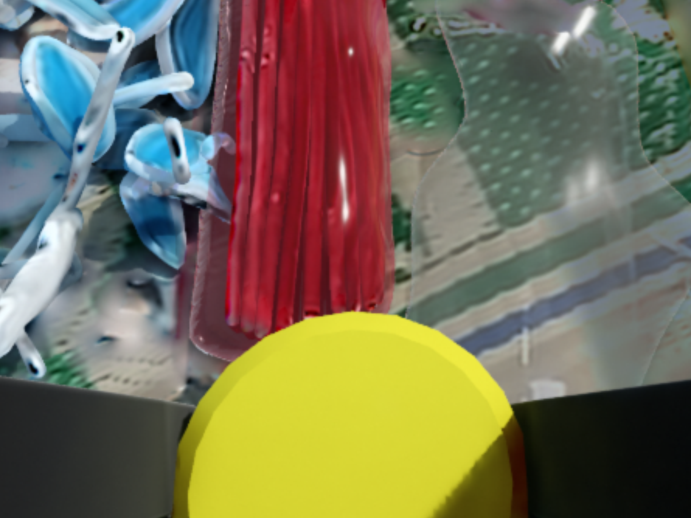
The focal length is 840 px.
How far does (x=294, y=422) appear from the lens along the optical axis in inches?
2.94

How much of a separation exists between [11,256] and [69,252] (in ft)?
0.11

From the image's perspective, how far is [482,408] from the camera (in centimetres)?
7.5

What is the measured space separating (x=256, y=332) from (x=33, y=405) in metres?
0.30

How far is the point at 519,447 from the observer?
7.5 cm

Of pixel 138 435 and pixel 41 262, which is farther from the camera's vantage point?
pixel 41 262

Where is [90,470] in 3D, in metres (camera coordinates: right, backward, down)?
(-0.016, -0.053, 0.013)

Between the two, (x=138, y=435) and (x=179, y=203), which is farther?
(x=179, y=203)

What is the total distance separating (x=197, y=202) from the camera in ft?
1.18

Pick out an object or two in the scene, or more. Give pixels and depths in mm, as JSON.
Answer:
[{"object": "artificial flower", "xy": [48, 272], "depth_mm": 314}]

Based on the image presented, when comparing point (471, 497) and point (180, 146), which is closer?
point (471, 497)

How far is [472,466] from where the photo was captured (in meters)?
0.07

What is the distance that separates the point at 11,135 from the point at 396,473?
0.35 m

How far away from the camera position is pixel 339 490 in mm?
73

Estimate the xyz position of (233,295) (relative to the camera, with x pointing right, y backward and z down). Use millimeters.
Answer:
(-45, -342, 15)

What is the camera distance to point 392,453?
7.4 cm

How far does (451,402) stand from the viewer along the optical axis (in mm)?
75
